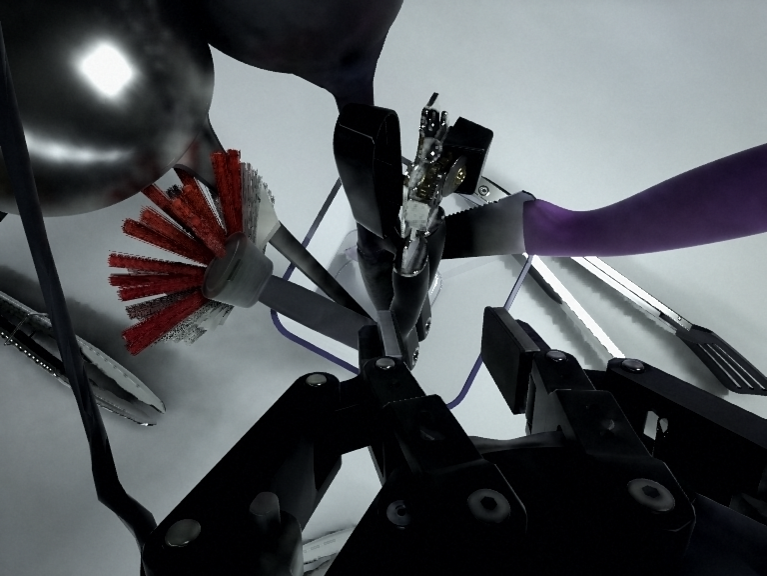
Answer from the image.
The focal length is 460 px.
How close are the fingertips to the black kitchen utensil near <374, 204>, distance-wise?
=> 5.9 cm
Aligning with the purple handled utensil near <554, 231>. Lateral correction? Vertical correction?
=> right 5.8 cm / up 3.0 cm
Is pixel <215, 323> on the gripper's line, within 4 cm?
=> nope
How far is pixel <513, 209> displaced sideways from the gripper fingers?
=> right 4.6 cm
